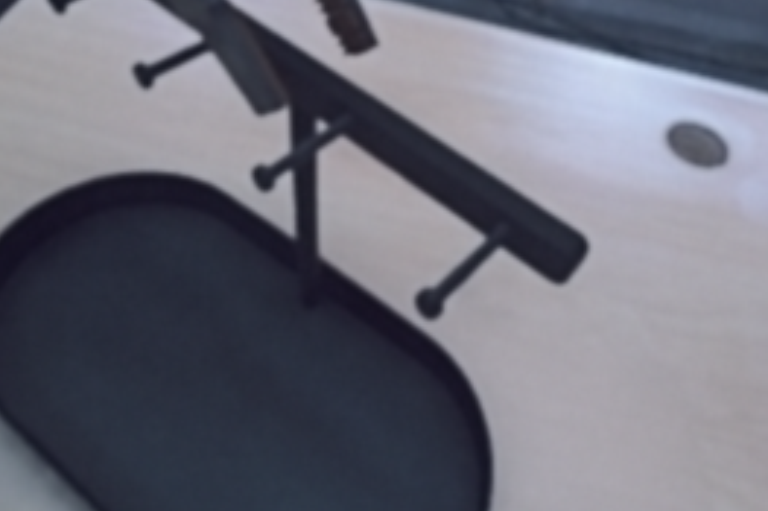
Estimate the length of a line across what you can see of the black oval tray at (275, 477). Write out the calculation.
Physical size ≈ 30.2 cm
Edges: (44, 198), (492, 493)
Size in the image = sqrt((492 - 44)^2 + (493 - 198)^2) = 536 px
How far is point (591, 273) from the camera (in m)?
0.424
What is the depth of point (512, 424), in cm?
35.7
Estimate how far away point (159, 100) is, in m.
0.473
